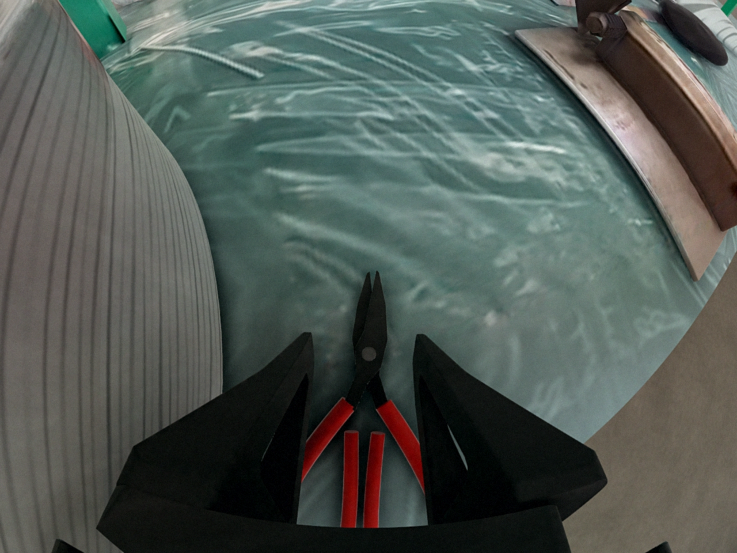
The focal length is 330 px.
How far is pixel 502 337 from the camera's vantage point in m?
0.13

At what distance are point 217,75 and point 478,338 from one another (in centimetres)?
21.9

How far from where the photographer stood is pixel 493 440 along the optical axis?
49mm

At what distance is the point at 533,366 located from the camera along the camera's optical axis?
0.430 feet

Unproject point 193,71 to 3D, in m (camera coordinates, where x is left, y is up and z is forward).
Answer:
(0.121, 0.142, 0.172)

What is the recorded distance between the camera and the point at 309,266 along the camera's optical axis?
0.460 ft

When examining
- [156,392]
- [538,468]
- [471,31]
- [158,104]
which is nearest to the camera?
[538,468]

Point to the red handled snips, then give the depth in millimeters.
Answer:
[373, 351], 124 millimeters

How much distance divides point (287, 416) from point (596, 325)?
148 millimetres

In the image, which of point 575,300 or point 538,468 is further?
point 575,300

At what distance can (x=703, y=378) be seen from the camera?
2.704ft

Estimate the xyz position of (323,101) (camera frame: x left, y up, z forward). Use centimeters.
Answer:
(2.5, 9.7, 16.3)

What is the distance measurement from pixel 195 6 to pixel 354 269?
0.30 m

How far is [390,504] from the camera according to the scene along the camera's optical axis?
0.379ft

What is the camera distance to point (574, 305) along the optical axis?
0.14 metres

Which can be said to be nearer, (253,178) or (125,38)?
(253,178)

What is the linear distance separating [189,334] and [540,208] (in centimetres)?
16.6

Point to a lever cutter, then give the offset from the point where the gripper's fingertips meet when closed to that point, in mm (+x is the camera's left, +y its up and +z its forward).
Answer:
[697, 136], offset (-247, 129, 23)

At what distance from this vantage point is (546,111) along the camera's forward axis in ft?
0.55
